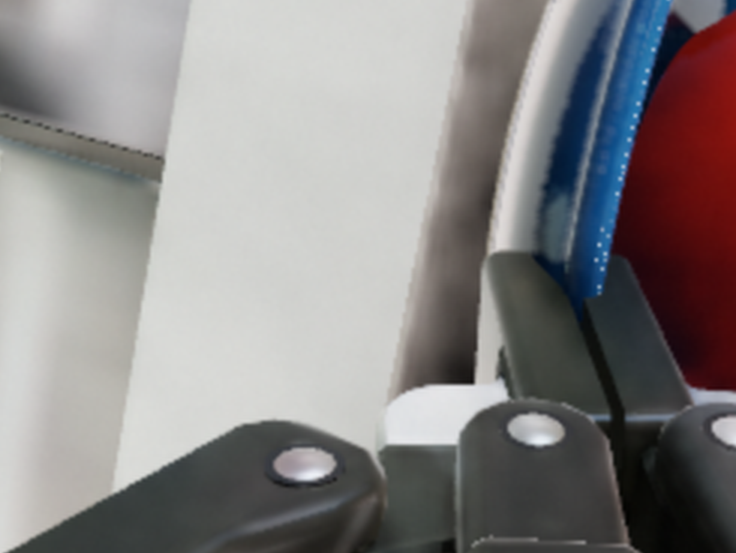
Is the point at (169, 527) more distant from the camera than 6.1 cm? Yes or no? Yes
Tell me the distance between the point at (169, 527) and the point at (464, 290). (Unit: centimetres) 10.2
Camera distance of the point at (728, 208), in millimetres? 181
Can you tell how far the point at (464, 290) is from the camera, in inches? 8.2
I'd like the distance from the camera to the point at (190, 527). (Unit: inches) 4.4
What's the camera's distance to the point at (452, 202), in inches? 7.8
